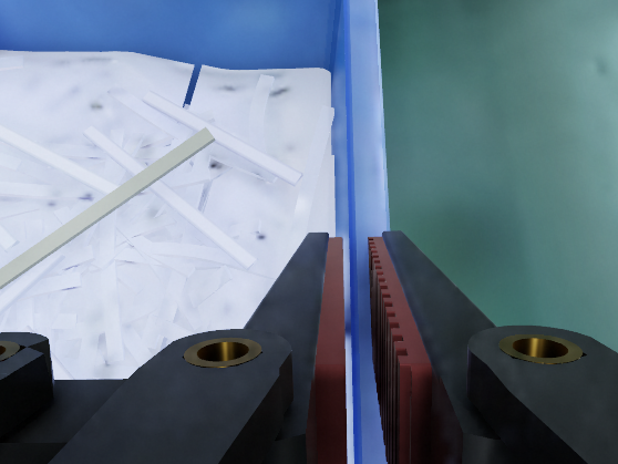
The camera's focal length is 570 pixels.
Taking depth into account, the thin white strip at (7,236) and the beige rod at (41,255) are 0.4 inches apart.
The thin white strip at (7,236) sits 5.9 inches from the camera.
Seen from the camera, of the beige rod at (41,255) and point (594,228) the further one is point (594,228).
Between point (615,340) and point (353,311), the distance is 4.7 inches.
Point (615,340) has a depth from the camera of 7.3 inches.
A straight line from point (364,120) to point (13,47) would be 4.6 inches long.
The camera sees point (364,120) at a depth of 5.3 inches.
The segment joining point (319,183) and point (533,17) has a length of 6.1 inches.
